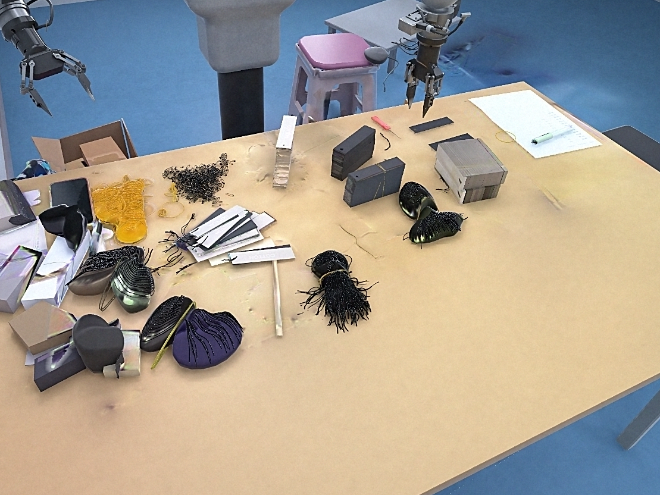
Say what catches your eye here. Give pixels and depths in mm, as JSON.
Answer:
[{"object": "white paper tag", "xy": [290, 121], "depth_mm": 1188}]

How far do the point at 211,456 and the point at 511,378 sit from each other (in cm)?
47.8

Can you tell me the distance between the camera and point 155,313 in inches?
35.25

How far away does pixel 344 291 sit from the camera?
3.164 ft

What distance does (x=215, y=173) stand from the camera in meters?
1.21

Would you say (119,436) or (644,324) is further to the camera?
(644,324)

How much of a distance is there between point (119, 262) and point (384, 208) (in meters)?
0.54

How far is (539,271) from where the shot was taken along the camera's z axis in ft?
3.50

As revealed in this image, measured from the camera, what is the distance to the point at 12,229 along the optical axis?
3.421ft

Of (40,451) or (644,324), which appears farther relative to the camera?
(644,324)

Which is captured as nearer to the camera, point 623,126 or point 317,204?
point 317,204

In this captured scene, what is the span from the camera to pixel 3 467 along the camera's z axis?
72.9 centimetres

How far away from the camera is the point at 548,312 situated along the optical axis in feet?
3.26

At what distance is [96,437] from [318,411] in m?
0.32

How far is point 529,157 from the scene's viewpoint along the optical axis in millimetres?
1348

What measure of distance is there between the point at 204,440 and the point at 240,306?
24.5 cm

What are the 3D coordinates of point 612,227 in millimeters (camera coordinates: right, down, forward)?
(603, -43, 1177)

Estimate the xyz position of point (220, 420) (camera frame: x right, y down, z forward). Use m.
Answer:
(-0.159, 0.252, 0.799)
